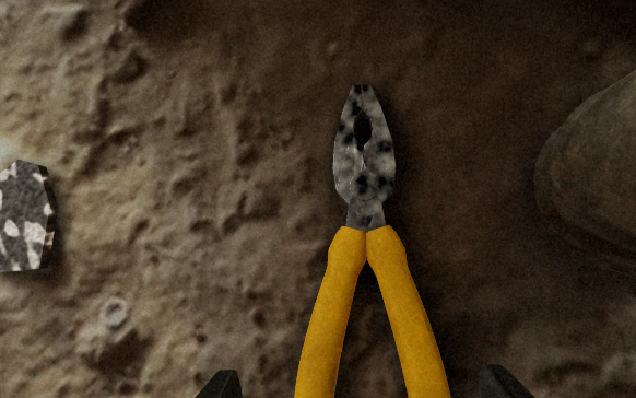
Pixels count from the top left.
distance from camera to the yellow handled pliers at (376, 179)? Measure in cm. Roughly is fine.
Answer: 15 centimeters or so.
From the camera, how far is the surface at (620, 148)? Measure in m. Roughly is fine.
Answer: It's about 0.09 meters away.
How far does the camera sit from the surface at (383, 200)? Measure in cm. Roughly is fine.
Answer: The surface at (383, 200) sits about 15 centimeters away.
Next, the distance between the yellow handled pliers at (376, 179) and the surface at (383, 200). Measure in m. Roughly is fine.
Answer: ~0.01 meters
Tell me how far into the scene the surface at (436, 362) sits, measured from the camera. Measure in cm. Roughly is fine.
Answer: The surface at (436, 362) sits about 13 centimeters away.
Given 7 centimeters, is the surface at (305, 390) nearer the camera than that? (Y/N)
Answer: N
